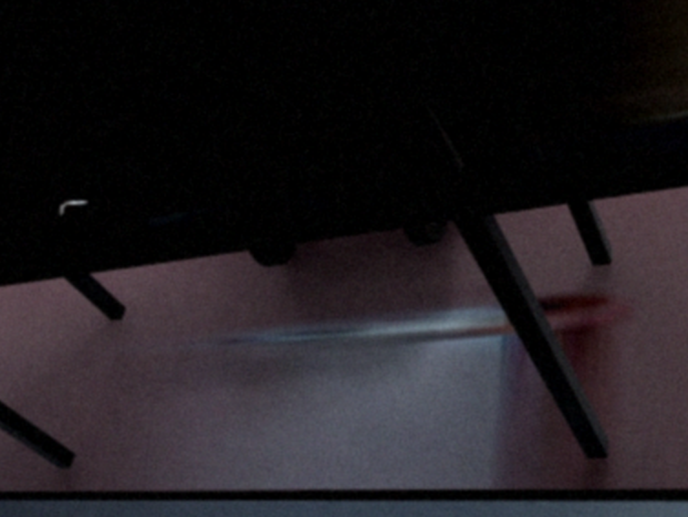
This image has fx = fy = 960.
In this image, which is closer: the spot at pixel <39, 411> or the spot at pixel <260, 154>? the spot at pixel <260, 154>
From the camera, how far is the spot at pixel <635, 497>? A rough figure will do. 157 cm
Distance of the spot at pixel <81, 433> from the lens? A rough figure will do. 215 cm
From where this photo was taken, how far away is the spot at pixel <166, 247>? A rough figure will do. 121 cm
which one closer to camera, the spot at pixel <79, 245> or the spot at pixel <269, 373>? the spot at pixel <79, 245>
